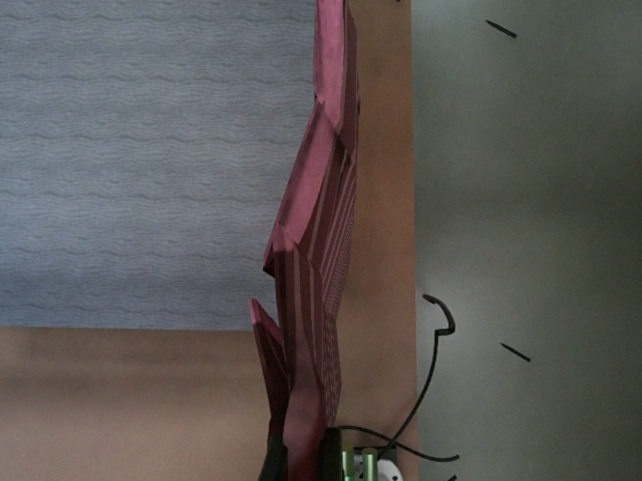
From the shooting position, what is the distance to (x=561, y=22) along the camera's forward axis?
137.7cm

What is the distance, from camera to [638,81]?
1377mm

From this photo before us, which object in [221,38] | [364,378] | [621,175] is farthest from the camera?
[621,175]

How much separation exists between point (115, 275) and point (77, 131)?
205 millimetres

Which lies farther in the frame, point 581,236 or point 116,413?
point 581,236

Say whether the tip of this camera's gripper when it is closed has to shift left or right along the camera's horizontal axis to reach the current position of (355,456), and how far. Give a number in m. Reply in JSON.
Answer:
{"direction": "right", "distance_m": 0.057}

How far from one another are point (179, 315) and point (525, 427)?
121.8 centimetres

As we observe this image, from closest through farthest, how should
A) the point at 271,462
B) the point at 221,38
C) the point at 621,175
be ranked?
the point at 271,462 < the point at 221,38 < the point at 621,175

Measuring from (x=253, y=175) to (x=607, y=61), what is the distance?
122.1 cm

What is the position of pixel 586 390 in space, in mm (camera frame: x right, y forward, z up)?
(787, 1450, -445)

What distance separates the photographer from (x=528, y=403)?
1463mm

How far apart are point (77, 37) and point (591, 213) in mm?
1354

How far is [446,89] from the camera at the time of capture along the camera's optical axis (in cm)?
140.9

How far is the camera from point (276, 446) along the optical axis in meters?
0.14

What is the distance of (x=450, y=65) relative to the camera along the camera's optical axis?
140.3 cm

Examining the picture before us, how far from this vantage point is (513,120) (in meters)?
1.41

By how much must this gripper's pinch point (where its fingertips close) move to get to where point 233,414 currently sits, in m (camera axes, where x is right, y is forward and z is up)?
(-0.134, 0.615, -0.205)

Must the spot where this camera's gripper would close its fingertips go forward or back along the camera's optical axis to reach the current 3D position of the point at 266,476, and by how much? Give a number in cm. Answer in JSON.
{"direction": "back", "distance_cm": 2.8}

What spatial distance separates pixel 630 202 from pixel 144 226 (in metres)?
1.35

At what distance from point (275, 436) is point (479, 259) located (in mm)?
1379

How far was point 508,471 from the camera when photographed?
4.864ft

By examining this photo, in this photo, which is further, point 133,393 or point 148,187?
point 133,393

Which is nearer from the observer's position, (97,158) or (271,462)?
(271,462)

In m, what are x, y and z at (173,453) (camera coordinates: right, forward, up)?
(-0.236, 0.779, -0.340)

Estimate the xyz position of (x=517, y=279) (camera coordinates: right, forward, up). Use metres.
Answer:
(0.577, 1.438, -0.114)

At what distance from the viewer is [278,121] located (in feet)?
2.16

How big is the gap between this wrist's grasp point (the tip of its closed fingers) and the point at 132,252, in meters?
0.59
